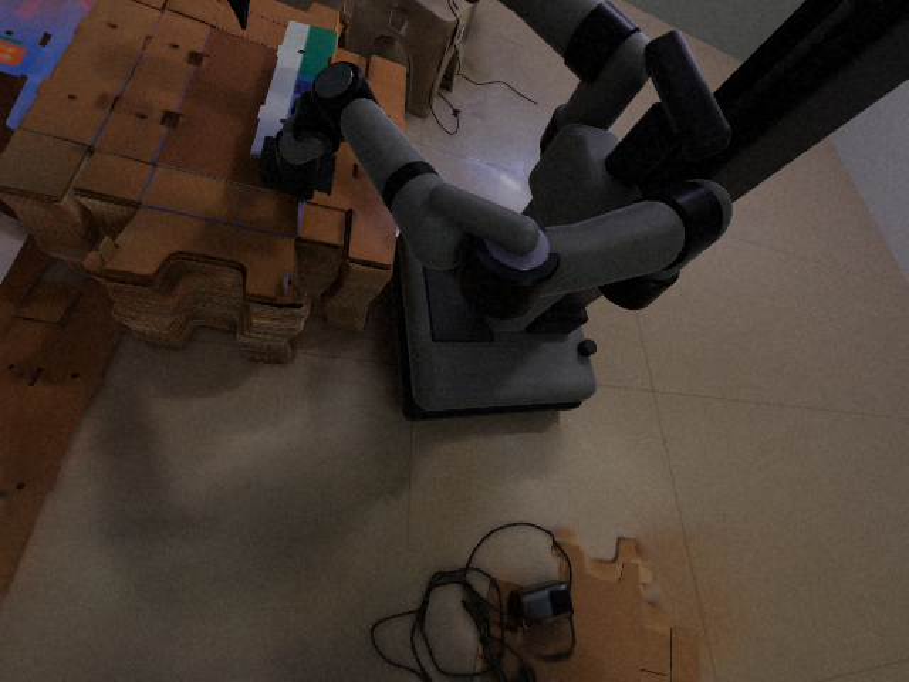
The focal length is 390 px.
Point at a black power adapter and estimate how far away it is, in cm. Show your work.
Pixel: (554, 604)
Edge pixels: (512, 611), (570, 596)
Size in the image = √((570 - 512)² + (611 - 596)²) = 60 px
True size ≈ 13.9 cm
Depth = focal length · true size / size in the image = 390 · 13.9 / 60 = 90.3 cm
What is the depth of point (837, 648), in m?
1.158
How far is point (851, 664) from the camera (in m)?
1.155
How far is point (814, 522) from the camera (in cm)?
132.0
